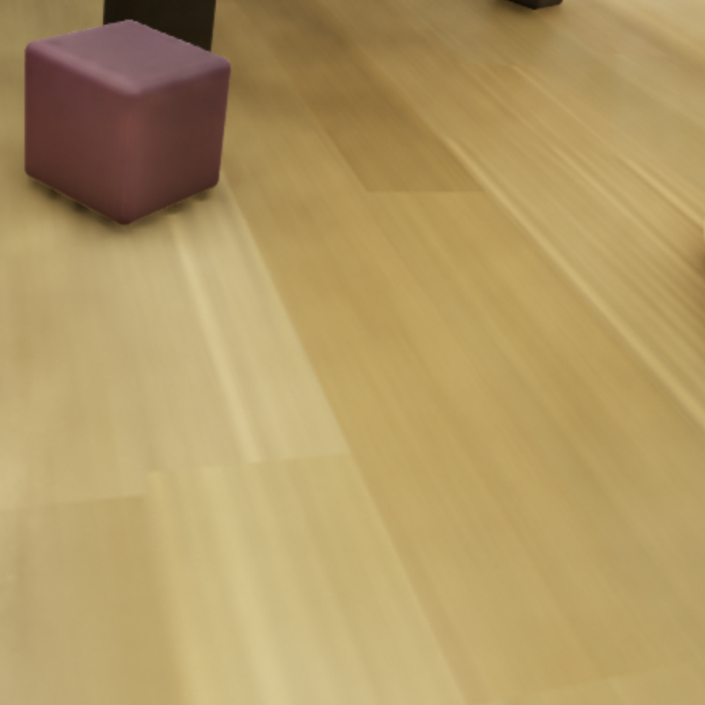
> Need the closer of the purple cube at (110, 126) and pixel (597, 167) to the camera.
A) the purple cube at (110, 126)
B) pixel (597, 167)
A
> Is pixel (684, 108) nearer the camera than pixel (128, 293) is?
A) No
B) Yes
A
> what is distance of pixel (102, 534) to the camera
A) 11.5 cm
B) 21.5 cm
A
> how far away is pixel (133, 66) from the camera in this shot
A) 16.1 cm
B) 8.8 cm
A
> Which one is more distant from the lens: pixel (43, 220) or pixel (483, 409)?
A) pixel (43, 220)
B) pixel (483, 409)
A
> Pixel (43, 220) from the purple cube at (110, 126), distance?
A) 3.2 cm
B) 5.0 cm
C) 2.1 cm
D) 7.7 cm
C
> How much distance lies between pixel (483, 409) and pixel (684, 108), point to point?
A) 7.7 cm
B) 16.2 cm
B
